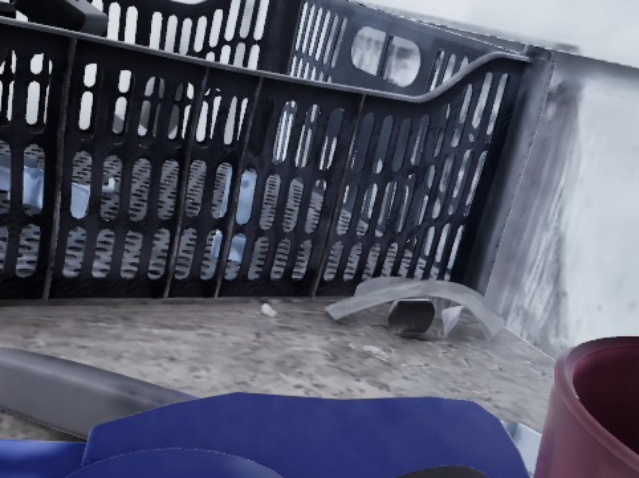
In the real world, how wide is the small black cylinder at (406, 311)?
(A) 3.0 centimeters (B) 5.2 centimeters
A

Judging from the image, how far is the black plastic crate at (387, 122) from the small black cylinder at (406, 311)?
(A) 25.5 centimeters (B) 14.2 centimeters (C) 45.8 centimeters
A

